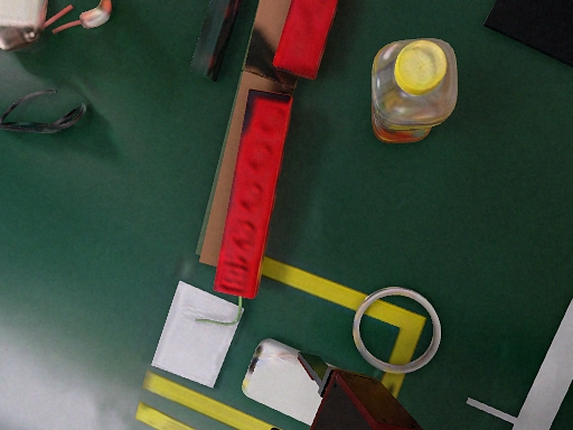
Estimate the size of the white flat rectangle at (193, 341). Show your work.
Actual size ≈ 10.2 cm
Edge pixels: (180, 375), (212, 294)
Size in the image = √((212 − 180)² + (375 − 294)²) = 87 px
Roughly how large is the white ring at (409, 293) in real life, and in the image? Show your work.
Actual size ≈ 9.1 cm
Edge pixels: (365, 299), (427, 361)
Size in the image = √((427 − 365)² + (361 − 299)²) = 88 px
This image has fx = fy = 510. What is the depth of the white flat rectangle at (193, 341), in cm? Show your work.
Depth = focal length × actual size ÷ size in the image = 510 × 10.2 ÷ 87 = 59.8 cm
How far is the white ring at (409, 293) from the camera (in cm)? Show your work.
Depth = focal length × actual size ÷ size in the image = 510 × 9.1 ÷ 88 = 52.7 cm
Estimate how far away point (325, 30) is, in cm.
50.2
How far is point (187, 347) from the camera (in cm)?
58.9
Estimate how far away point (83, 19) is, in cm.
57.6
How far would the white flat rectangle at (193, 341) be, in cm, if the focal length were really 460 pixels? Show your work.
Depth = focal length × actual size ÷ size in the image = 460 × 10.2 ÷ 87 = 53.9 cm
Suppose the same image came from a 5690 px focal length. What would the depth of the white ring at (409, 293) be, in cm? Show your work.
Depth = focal length × actual size ÷ size in the image = 5690 × 9.1 ÷ 88 = 588.4 cm
